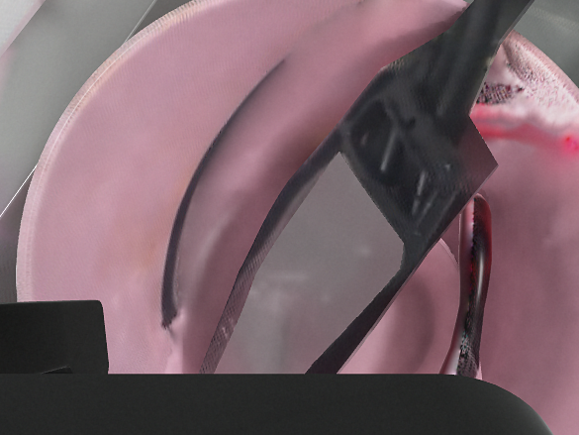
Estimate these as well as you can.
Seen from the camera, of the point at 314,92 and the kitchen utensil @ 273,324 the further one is the point at 314,92.
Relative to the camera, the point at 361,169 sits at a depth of 30.6 cm.
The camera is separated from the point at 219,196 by 40.7 cm.
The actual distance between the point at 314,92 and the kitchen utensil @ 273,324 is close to 14.9 cm.
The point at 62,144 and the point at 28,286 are 7.0 cm apart.
